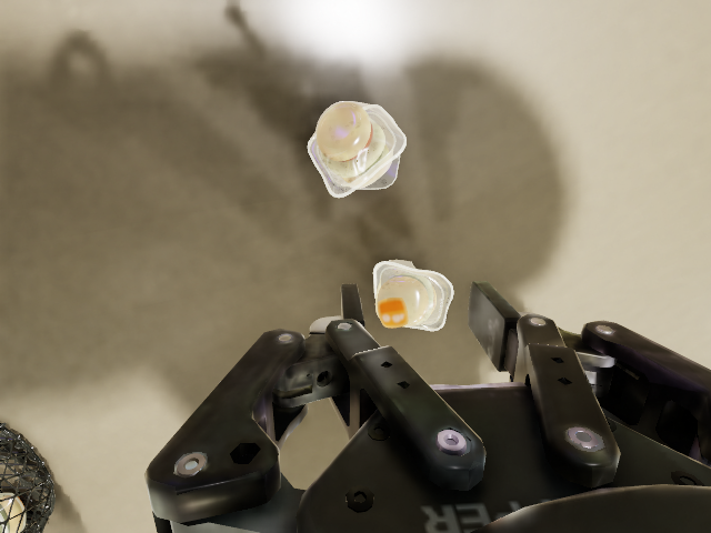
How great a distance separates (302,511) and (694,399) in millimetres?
97

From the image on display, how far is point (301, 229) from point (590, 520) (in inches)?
6.47

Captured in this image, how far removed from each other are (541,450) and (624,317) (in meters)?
0.17

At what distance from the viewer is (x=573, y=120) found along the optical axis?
0.589 ft

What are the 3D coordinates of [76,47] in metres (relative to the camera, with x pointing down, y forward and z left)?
(-0.090, 0.161, 0.114)

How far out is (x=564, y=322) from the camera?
0.703 ft

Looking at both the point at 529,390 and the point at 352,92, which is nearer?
the point at 529,390

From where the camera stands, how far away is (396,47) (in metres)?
0.17

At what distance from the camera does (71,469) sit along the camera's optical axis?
0.757ft

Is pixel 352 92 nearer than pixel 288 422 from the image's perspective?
No

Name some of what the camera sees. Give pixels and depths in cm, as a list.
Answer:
- black mesh basket (44,481): 22.4 cm

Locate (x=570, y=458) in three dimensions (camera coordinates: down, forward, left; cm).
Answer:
(3.5, 7.2, -3.9)

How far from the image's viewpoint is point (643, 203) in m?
0.19

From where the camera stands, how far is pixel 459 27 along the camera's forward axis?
0.541 feet

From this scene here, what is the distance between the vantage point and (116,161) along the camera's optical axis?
176 mm

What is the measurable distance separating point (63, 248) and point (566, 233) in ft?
0.80

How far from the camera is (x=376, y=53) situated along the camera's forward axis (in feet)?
0.55

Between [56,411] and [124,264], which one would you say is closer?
[124,264]
